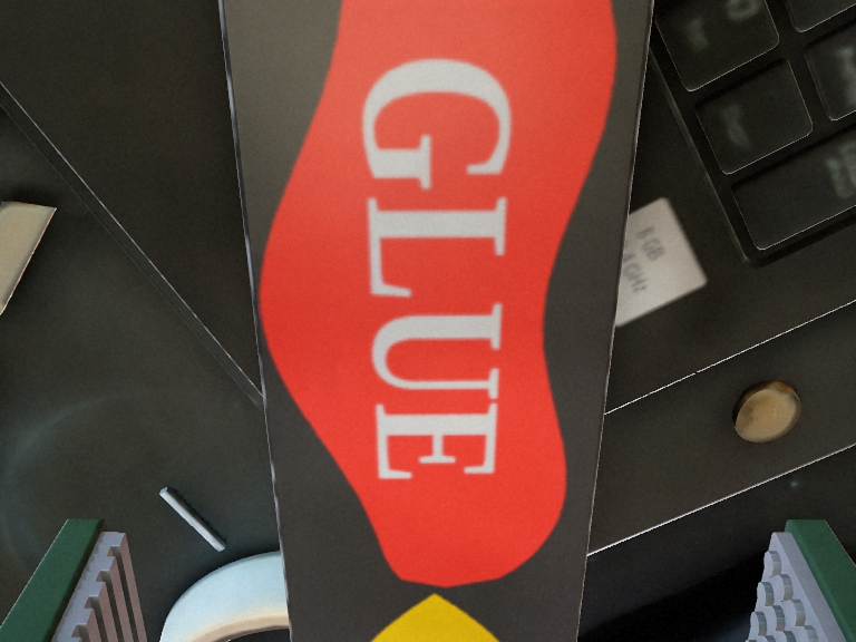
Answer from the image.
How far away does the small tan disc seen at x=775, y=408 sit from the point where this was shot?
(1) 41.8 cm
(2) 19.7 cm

2

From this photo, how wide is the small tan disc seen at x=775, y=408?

1.4 cm.

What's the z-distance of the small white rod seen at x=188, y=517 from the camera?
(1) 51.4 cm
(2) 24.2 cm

2

